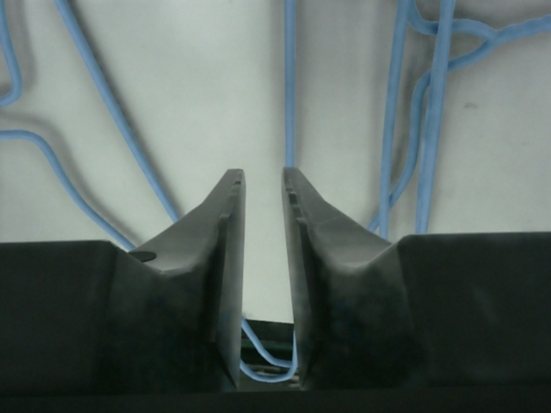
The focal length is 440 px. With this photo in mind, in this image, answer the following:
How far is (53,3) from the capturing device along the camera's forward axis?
169mm

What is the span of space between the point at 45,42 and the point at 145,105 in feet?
0.146

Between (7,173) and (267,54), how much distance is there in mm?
146

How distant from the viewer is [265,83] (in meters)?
0.182

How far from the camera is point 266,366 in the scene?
0.990 ft

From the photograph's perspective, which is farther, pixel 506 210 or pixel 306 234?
pixel 506 210

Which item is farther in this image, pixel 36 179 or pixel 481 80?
pixel 36 179

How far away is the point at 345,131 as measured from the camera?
0.631ft

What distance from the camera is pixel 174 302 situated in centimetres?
5.5

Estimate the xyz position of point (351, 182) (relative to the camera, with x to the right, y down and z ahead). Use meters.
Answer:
(0.036, -0.011, 0.208)

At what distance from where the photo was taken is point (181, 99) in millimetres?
189

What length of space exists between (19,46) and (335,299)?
18.0 cm

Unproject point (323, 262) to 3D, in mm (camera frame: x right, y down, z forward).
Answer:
(8, 9, 73)

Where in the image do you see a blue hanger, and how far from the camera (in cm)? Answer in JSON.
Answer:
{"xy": [290, 71], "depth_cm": 16.5}

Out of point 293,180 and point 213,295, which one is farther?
point 293,180

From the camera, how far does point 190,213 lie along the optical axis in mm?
102

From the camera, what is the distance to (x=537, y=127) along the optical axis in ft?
0.602

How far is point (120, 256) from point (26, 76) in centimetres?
18.8
